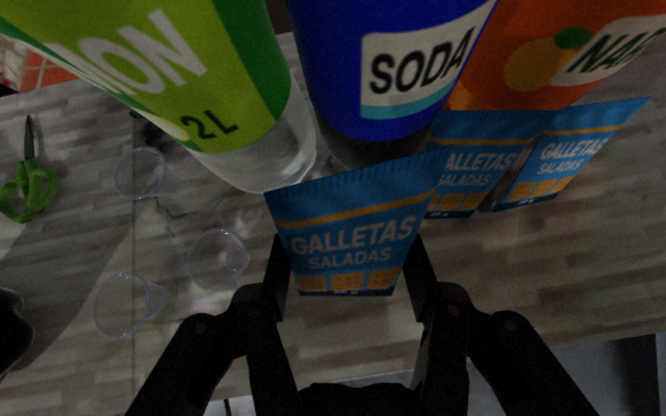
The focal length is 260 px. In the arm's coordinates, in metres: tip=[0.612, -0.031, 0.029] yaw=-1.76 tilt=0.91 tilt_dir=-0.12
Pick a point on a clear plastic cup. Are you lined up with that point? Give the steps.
Clear plastic cup: pixel (219, 267)
Where the gripper would land if lowered straight down: (351, 250)
Error right in the picture ≈ -0.125 m
Error up in the picture ≈ -0.017 m
Picture right, in the arm's axes = (cos(yaw), sin(yaw)) = (cos(-1.76), sin(-1.76)) = (-0.188, -0.982)
Picture up, in the arm's axes = (-sin(yaw), cos(yaw)) = (0.982, -0.188)
Move = error right × picture right + error up × picture up = -0.125 × (-0.188, -0.982) + (-0.017) × (0.982, -0.188) = (0.007, 0.126) m
New position = tip + move = (0.612, -0.031) + (0.007, 0.126) = (0.619, 0.095) m
Distance to move = √(0.007² + 0.126²) = 0.126 m
Lined up (within 0.02 m)? 0.126 ≥ 0.02, so no
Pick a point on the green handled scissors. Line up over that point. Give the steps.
Green handled scissors: pixel (24, 178)
Where the gripper would land if lowered straight down: (351, 250)
Error right in the picture ≈ -0.368 m
Error up in the picture ≈ 0.081 m
Picture right, in the arm's axes = (cos(yaw), sin(yaw)) = (cos(-1.76), sin(-1.76)) = (-0.188, -0.982)
Picture up, in the arm's axes = (-sin(yaw), cos(yaw)) = (0.982, -0.188)
Move = error right × picture right + error up × picture up = -0.368 × (-0.188, -0.982) + 0.081 × (0.982, -0.188) = (0.149, 0.346) m
New position = tip + move = (0.612, -0.031) + (0.149, 0.346) = (0.761, 0.315) m
Distance to move = √(0.149² + 0.346²) = 0.377 m
Lined up before moving (within 0.02 m)? 0.377 ≥ 0.02, so no
